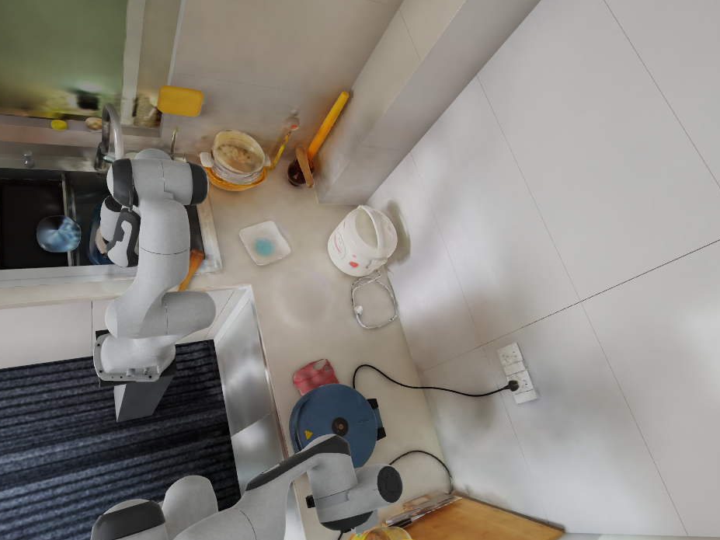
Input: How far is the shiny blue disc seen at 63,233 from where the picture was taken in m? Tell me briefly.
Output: Its depth is about 1.47 m.
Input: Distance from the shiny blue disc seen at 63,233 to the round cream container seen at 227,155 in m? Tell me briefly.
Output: About 0.62 m apart.
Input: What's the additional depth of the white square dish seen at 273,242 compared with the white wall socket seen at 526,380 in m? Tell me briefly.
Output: Depth difference is 0.41 m.
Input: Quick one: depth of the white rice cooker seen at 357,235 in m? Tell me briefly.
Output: Close to 1.74 m.
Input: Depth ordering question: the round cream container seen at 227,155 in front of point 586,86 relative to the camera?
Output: no
